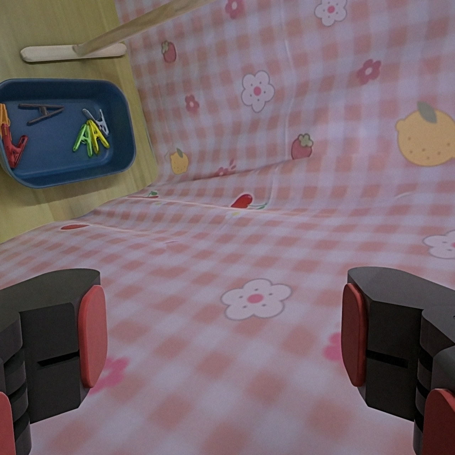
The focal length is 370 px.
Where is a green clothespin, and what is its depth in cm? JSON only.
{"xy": [79, 137], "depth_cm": 69.9}
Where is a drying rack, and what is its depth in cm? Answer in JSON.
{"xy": [108, 42], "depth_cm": 62.5}
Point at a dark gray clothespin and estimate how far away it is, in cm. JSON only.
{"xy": [46, 113], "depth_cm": 64.7}
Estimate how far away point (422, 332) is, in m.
0.103
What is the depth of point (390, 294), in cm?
12.7
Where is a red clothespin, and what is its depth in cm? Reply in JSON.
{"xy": [21, 146], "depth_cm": 62.1}
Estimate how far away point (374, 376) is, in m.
0.124
